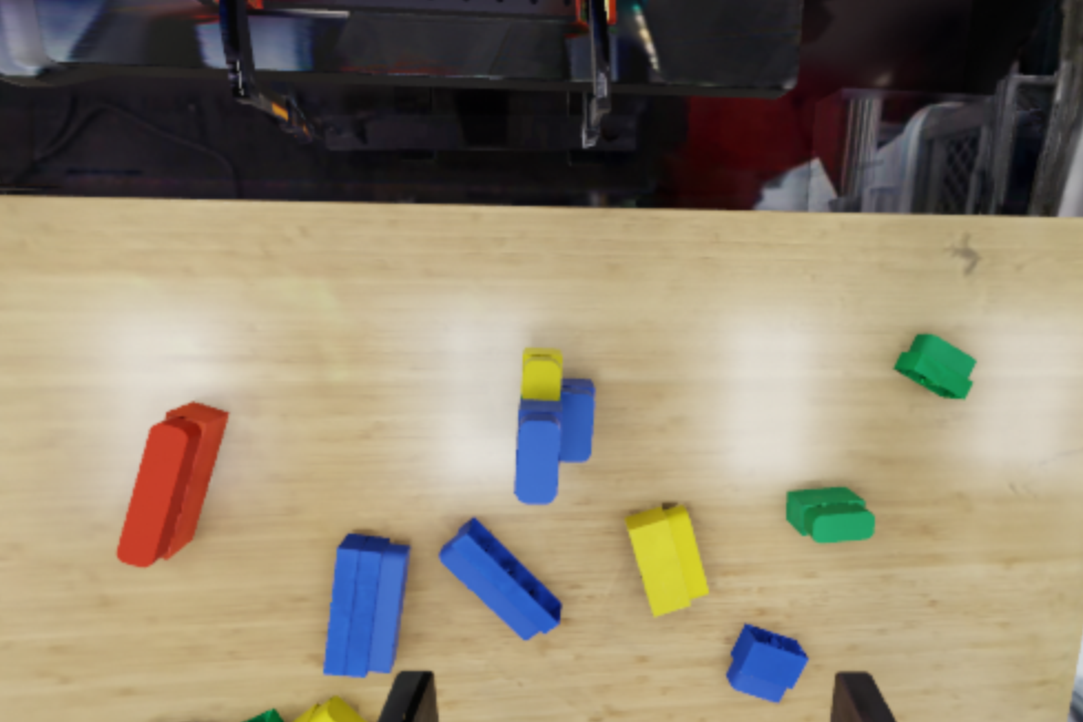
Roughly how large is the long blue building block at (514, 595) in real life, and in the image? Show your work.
Real span ≈ 13.0 cm
Edge pixels: (455, 536), (550, 631)
Span in pixels = √((550 - 455)² + (631 - 536)²) = 134 px
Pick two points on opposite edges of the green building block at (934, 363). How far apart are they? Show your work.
Real span ≈ 6.5 cm
Edge pixels: (910, 349), (971, 385)
Span in pixels = √((971 - 910)² + (385 - 349)²) = 71 px
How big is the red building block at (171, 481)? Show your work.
Real span ≈ 13.5 cm
Edge pixels: (147, 566), (195, 403)
Span in pixels = √((195 - 147)² + (566 - 403)²) = 170 px
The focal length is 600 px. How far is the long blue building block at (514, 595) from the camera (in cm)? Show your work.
Distance from the camera = focal length · real span / span in pixels = 600 · 13.0 / 134 = 58.2 cm
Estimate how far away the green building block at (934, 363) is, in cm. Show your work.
Distance from the camera = focal length · real span / span in pixels = 600 · 6.5 / 71 = 54.9 cm
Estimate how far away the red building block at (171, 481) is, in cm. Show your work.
Distance from the camera = focal length · real span / span in pixels = 600 · 13.5 / 170 = 47.6 cm
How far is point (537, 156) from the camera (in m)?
1.249
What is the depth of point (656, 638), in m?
0.623
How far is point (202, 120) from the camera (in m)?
1.164
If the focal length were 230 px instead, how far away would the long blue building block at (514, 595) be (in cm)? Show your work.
Distance from the camera = focal length · real span / span in pixels = 230 · 13.0 / 134 = 22.3 cm
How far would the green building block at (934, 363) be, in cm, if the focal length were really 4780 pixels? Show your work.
Distance from the camera = focal length · real span / span in pixels = 4780 · 6.5 / 71 = 437.6 cm
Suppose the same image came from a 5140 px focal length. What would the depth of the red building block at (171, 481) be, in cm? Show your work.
Distance from the camera = focal length · real span / span in pixels = 5140 · 13.5 / 170 = 408.2 cm
